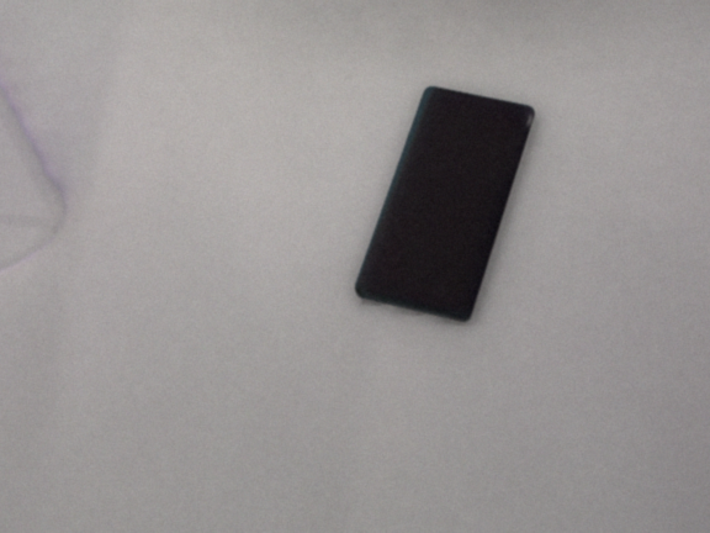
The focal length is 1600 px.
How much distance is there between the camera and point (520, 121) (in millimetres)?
992

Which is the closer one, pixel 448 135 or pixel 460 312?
pixel 460 312

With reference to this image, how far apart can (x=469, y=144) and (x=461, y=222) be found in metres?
0.056

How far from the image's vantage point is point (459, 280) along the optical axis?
3.090ft

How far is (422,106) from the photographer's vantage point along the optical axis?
100.4cm

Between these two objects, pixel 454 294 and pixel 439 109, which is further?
pixel 439 109

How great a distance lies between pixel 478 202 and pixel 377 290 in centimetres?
8.4

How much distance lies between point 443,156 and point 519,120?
2.09 inches

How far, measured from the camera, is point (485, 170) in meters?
0.977

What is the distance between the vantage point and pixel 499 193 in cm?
96.8

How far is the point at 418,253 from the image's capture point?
3.128 ft

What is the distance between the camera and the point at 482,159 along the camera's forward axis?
98.1 centimetres

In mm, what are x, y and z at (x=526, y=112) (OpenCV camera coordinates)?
(106, -95, 995)

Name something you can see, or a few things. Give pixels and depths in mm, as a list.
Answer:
- black phone (451, 248): 953 mm

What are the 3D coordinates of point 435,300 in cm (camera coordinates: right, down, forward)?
(4.7, 2.0, 93.7)

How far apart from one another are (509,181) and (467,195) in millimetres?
27

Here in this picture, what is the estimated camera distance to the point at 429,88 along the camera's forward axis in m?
1.011
